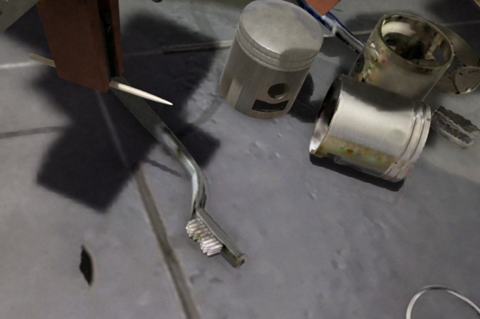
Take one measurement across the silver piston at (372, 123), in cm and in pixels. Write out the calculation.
Physical size ~ 5.7 cm
Endpoints: (357, 170), (384, 88)
Size in pixels = sqrt((384 - 357)**2 + (170 - 88)**2) = 86 px
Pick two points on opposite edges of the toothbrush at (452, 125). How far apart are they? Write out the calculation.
Physical size ~ 2.0 cm
Endpoints: (446, 138), (459, 115)
Size in pixels = sqrt((459 - 446)**2 + (138 - 115)**2) = 26 px
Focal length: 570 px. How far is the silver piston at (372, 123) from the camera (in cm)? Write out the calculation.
Distance from the camera = focal length * physical size / size in pixels = 570 * 5.7 / 86 = 37.8 cm
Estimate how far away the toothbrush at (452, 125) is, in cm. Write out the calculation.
Distance from the camera = focal length * physical size / size in pixels = 570 * 2.0 / 26 = 43.8 cm
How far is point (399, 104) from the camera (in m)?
0.36
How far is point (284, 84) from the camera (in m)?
0.39
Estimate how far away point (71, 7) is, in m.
0.24
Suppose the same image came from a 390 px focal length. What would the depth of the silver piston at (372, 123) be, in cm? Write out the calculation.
Distance from the camera = focal length * physical size / size in pixels = 390 * 5.7 / 86 = 25.8 cm
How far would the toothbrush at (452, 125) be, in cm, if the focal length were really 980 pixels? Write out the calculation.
Distance from the camera = focal length * physical size / size in pixels = 980 * 2.0 / 26 = 75.4 cm
